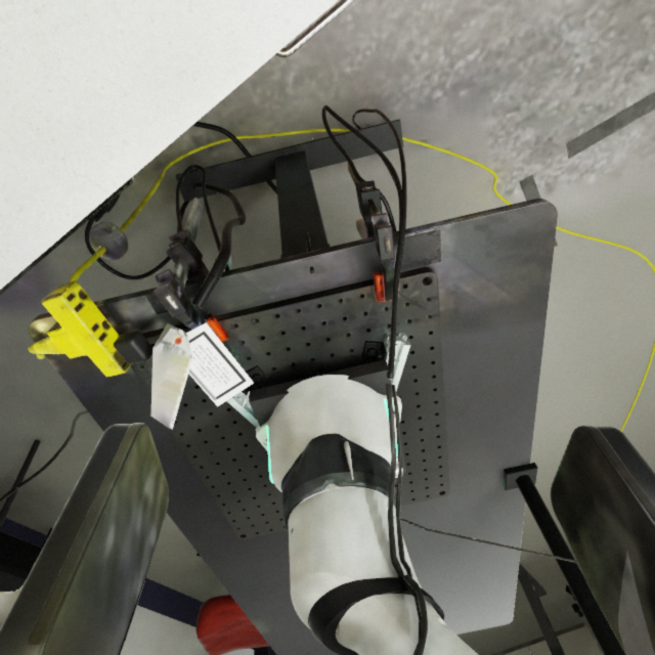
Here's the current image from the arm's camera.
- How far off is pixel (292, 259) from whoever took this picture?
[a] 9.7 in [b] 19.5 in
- b
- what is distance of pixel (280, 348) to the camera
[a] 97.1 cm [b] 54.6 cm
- b
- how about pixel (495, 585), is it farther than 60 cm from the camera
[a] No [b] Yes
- b
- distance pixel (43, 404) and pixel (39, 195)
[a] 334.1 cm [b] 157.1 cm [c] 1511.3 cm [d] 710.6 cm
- b
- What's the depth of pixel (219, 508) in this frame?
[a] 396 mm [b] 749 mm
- b
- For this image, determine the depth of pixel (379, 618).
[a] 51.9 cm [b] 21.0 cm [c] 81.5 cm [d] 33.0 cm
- d
